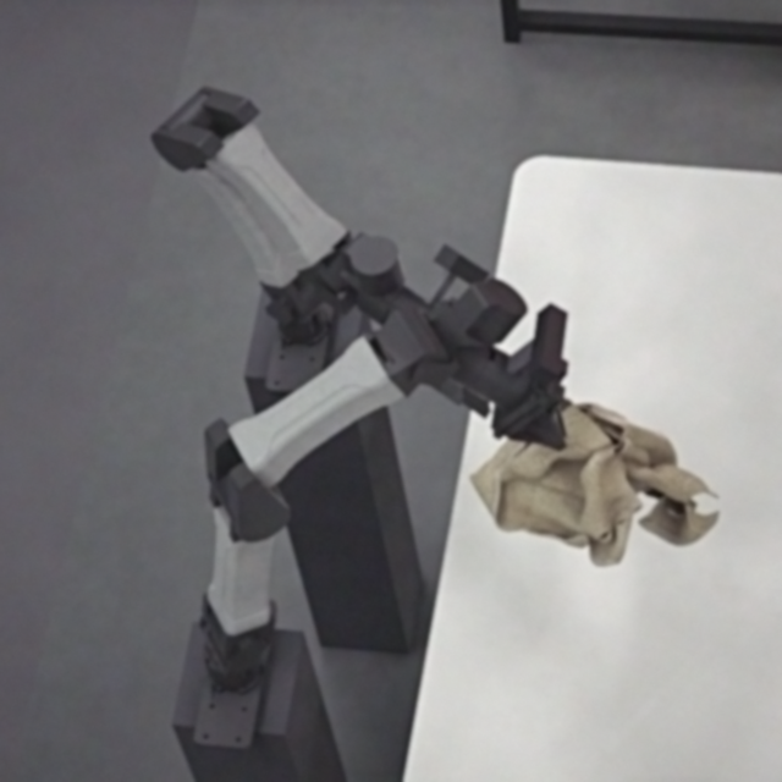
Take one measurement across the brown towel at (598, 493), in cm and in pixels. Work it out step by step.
Actual span ≈ 18.2 cm
Edges: (549, 537), (665, 435)
Span in pixels = √((665 - 549)² + (537 - 435)²) = 154 px
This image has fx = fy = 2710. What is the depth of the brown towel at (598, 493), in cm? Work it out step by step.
Depth = focal length · actual span / span in pixels = 2710 · 18.2 / 154 = 320.3 cm
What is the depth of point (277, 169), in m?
3.261
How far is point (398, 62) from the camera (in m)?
4.788
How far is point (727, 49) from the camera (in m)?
4.733
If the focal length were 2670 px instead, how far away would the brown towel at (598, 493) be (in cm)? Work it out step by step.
Depth = focal length · actual span / span in pixels = 2670 · 18.2 / 154 = 315.5 cm
